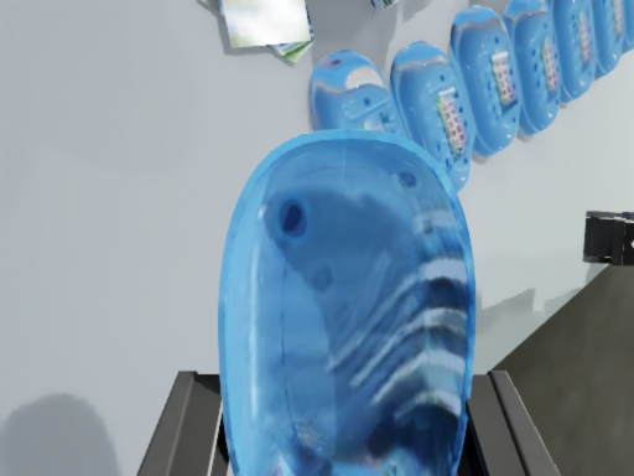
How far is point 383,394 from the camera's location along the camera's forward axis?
0.14 meters

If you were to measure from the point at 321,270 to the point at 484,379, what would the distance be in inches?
1.94

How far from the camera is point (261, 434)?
0.13 metres

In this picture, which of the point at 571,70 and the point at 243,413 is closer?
the point at 243,413

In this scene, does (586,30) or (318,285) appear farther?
(586,30)

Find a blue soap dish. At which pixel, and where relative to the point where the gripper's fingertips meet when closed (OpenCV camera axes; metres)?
(375, 398), offset (0.010, 0.006, 0.005)

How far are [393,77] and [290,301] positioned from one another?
0.22 meters

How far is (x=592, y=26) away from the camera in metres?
0.42

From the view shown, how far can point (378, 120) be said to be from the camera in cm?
28.0

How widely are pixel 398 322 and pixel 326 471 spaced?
0.05 metres

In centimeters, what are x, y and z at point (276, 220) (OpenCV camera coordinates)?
(-1.0, -0.5, 12.0)

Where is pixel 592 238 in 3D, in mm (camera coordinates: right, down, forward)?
(174, 0, 301)

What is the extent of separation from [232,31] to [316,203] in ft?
0.49

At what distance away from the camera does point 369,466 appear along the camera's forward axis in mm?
140

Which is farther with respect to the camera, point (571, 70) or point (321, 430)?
point (571, 70)

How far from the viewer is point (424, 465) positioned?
5.13 inches

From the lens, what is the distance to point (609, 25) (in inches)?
17.46

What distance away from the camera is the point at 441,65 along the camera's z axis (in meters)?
0.31
